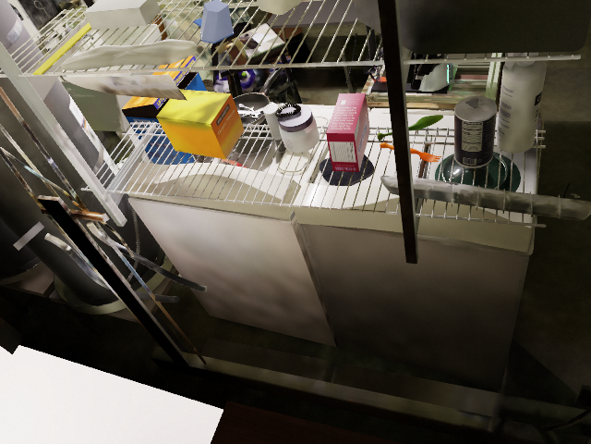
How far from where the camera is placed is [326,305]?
1.951m

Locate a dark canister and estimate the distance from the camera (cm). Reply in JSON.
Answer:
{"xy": [476, 139], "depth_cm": 105.0}

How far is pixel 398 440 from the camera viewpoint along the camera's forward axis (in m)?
1.921

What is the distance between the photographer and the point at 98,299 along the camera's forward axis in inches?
83.89

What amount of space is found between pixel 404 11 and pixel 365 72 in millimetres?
1554

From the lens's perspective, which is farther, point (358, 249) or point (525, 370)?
point (525, 370)

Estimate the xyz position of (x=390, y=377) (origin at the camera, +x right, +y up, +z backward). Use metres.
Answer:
(0.395, -0.650, -2.057)

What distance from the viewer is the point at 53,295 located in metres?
2.296

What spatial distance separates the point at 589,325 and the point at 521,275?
95.3 centimetres

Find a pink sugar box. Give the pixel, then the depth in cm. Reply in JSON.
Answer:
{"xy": [355, 123], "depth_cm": 112.4}

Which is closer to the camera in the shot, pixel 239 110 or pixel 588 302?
pixel 239 110

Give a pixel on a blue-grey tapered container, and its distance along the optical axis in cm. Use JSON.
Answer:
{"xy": [211, 20], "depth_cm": 97.0}

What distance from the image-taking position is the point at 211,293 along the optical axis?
89.24 inches

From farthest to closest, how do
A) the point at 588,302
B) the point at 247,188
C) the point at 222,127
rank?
the point at 588,302, the point at 247,188, the point at 222,127

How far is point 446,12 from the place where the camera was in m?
0.714

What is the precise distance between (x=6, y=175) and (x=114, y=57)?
0.851m

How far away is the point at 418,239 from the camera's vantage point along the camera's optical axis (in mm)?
1426

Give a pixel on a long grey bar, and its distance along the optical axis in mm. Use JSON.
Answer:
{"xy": [500, 200], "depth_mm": 1011}

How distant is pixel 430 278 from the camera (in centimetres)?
154.5

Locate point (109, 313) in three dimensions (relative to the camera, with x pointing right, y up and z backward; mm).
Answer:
(-812, -397, -2150)

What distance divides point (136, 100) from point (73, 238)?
52.6 centimetres
